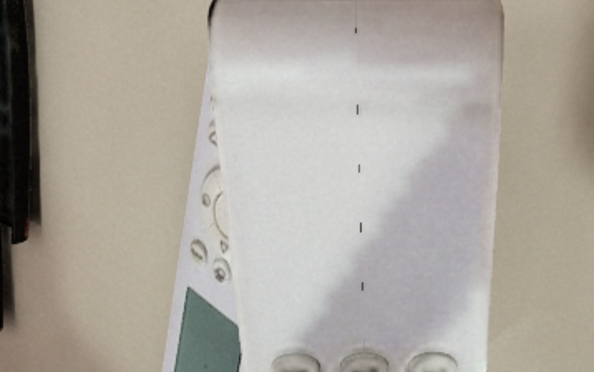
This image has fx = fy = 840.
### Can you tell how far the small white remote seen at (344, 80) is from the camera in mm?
The depth is 114 mm.

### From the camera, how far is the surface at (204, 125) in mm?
I'd say 291 mm.

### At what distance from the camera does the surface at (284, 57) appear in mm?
The camera is 114 mm from the surface at (284, 57).

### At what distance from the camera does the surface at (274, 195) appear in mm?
Around 125 mm.

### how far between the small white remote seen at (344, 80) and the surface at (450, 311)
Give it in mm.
They're about 43 mm apart.

